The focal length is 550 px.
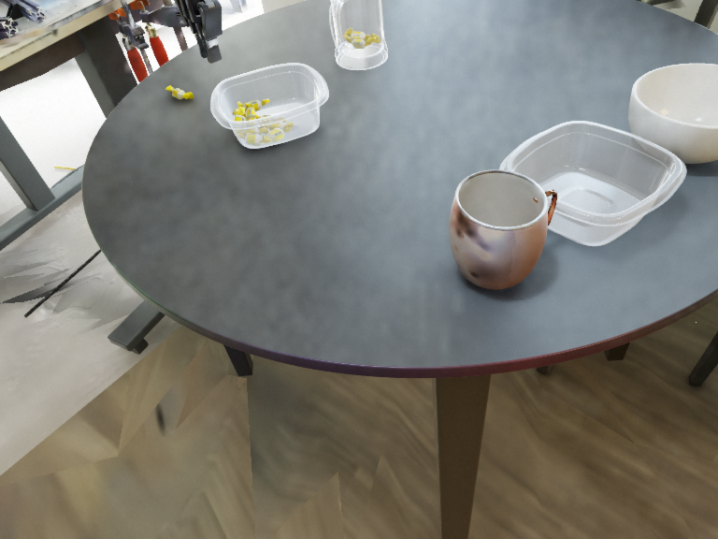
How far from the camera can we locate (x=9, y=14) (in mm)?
1048

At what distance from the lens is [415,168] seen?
74.8cm

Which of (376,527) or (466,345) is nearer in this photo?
(466,345)

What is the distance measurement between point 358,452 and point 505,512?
33.9cm

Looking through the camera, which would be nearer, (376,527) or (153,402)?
(376,527)

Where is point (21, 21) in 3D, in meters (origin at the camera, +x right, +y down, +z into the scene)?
(-0.635, -0.466, 1.029)

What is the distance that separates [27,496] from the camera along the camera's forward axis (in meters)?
1.27

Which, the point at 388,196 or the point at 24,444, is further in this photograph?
the point at 24,444

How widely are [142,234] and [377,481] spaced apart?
78.0 centimetres

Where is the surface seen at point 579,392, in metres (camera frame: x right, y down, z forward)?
(0.524, 0.293, 1.299)

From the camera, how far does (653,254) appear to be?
593mm

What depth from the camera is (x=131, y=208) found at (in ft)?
2.47

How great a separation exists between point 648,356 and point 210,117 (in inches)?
45.44

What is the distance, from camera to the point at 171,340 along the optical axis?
1.55 metres

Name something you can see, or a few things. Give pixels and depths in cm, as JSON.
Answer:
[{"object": "empty clear lunch box", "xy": [565, 160], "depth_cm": 70.5}, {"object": "clear glass mug", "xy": [366, 23], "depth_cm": 91.9}, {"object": "copper mug", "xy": [495, 248], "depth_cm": 51.5}]

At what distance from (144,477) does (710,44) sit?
142.7 centimetres

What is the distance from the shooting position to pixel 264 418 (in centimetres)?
134.3

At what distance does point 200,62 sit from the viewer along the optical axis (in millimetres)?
1067
